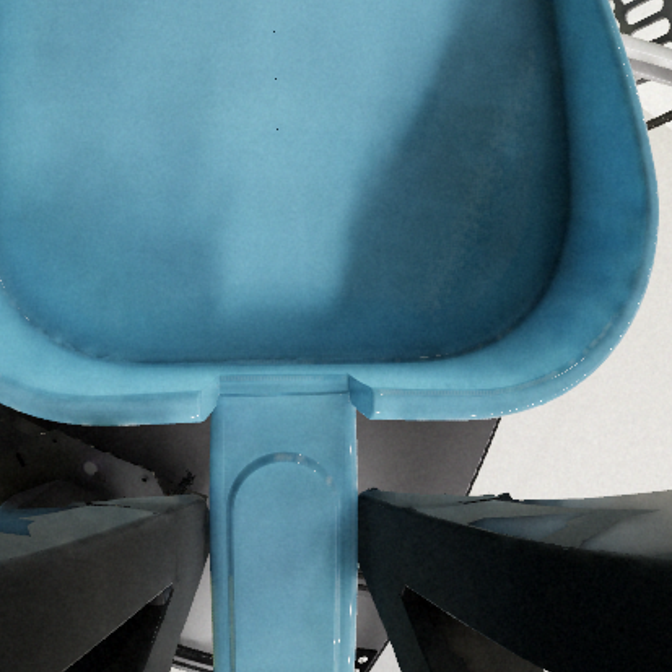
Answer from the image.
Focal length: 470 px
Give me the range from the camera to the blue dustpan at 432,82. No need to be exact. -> About 0.09 m
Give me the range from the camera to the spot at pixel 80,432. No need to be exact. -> About 0.37 m
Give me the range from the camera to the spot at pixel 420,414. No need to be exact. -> About 0.07 m
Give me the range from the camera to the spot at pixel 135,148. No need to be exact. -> About 0.08 m
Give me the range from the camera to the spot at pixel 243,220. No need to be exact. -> About 0.09 m
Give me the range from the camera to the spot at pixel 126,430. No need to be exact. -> About 0.37 m
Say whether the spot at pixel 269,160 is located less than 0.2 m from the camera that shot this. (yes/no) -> Yes
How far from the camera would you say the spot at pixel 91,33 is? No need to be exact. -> About 0.08 m
